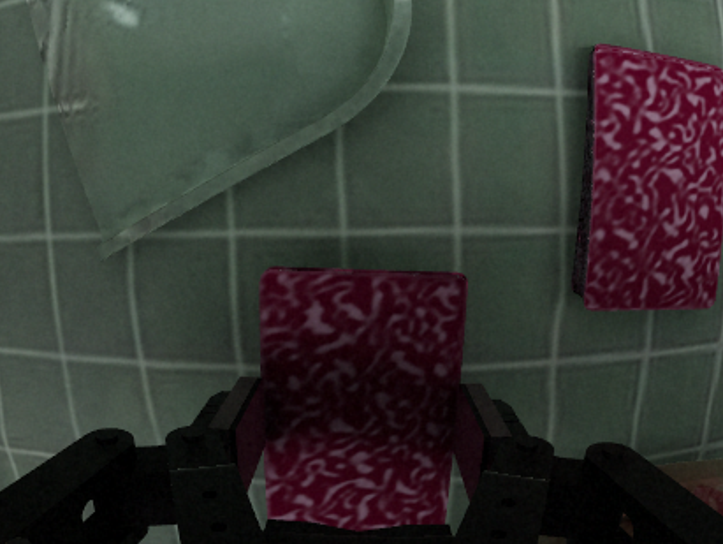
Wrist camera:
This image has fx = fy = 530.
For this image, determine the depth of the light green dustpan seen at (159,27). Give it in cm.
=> 15.9
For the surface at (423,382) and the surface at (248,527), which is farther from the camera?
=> surface at (423,382)
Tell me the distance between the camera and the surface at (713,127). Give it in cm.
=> 15.3
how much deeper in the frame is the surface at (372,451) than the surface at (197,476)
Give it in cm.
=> 6.8
